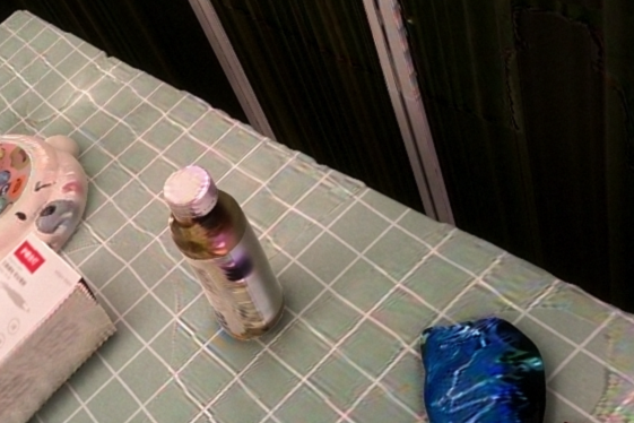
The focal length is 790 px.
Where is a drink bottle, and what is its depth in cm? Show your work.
Location: (217, 261)
Edge pixels: (200, 282), (262, 247)
Span in the image = sqrt((262 - 200)^2 + (282 - 247)^2) = 71 px
Actual span ≈ 5.9 cm
Depth = focal length * actual span / span in the image = 790 * 5.9 / 71 = 65.6 cm
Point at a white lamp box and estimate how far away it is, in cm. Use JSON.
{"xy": [3, 352], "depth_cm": 68.9}
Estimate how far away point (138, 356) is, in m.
0.73
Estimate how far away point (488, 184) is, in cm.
95.2
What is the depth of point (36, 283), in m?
0.73
